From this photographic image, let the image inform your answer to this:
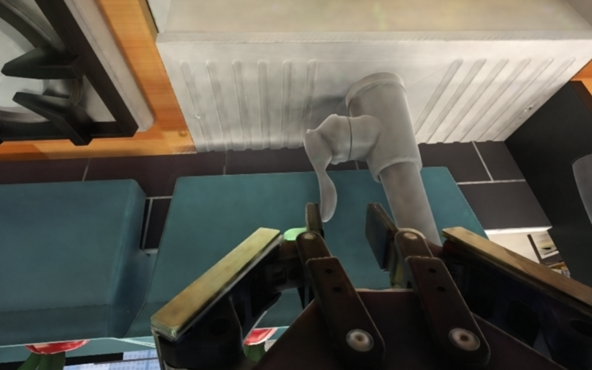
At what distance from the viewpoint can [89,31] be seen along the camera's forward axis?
0.16 m

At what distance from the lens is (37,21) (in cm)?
14.9

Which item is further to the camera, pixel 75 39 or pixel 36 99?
pixel 36 99

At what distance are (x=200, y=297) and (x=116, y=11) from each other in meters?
0.17

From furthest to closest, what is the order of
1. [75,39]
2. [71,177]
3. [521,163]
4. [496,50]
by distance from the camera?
[521,163]
[71,177]
[496,50]
[75,39]

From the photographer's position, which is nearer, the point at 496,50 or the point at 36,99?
the point at 36,99

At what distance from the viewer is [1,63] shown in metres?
0.16

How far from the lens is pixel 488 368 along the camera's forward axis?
2.81 inches

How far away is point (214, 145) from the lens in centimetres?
28.1

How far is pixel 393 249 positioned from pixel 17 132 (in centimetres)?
27.3

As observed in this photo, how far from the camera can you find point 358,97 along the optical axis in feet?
0.74

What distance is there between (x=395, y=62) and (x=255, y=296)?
190 millimetres

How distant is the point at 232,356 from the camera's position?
0.08 m

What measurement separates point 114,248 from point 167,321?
15.3cm

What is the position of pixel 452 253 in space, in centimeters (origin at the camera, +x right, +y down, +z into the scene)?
(6.2, 2.7, 11.8)

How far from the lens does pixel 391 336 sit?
0.08 m

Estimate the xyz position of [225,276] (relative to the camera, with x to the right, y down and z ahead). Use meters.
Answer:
(-0.023, 0.030, 0.094)
